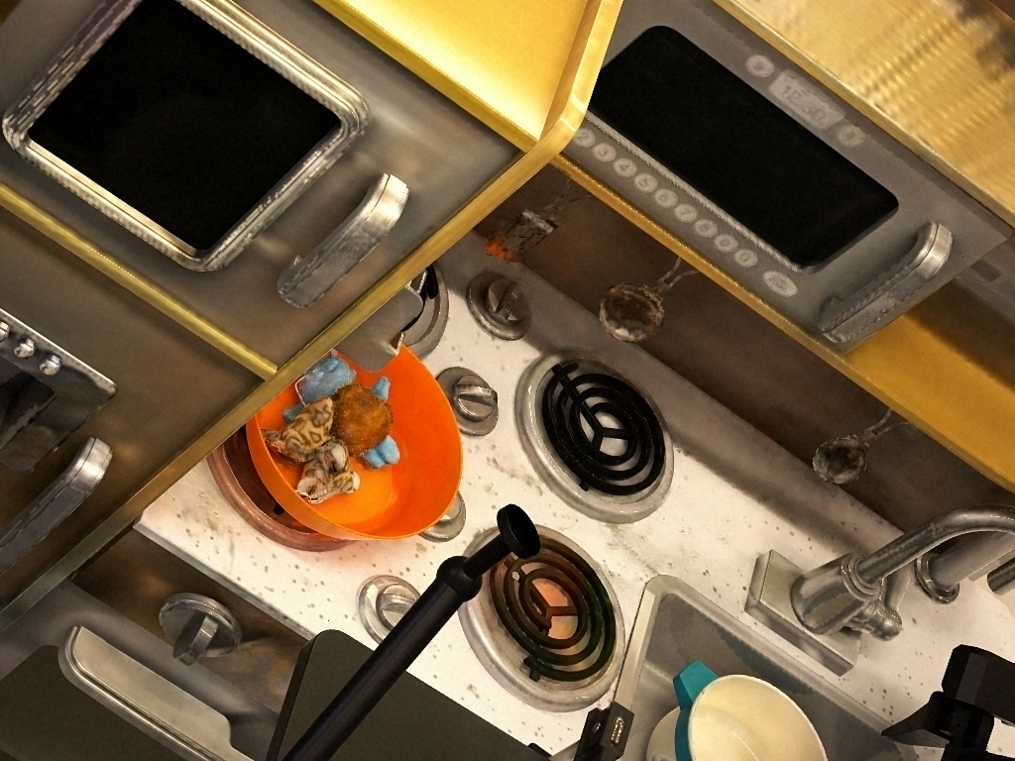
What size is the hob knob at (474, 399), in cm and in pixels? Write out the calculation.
True size ~ 3.3 cm
Endpoints: (455, 381), (490, 414)
Size in the image = sqrt((490 - 455)**2 + (414 - 381)**2) = 48 px
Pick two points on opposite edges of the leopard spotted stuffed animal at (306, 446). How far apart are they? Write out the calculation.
True size ~ 5.6 cm
Endpoints: (296, 416), (326, 500)
Size in the image = sqrt((326 - 296)**2 + (500 - 416)**2) = 89 px
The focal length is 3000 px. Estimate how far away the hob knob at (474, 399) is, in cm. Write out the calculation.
Distance = focal length * true size / size in the image = 3000 * 3.3 / 48 = 206.2 cm
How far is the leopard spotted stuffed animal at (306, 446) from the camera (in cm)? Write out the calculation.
Distance = focal length * true size / size in the image = 3000 * 5.6 / 89 = 188.8 cm
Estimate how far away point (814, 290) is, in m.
1.888
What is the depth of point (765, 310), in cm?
190.2
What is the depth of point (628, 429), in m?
2.118
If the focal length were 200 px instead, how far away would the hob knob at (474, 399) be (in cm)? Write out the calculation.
Distance = focal length * true size / size in the image = 200 * 3.3 / 48 = 13.8 cm
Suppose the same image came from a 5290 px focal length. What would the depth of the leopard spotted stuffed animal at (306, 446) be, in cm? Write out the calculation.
Distance = focal length * true size / size in the image = 5290 * 5.6 / 89 = 332.9 cm
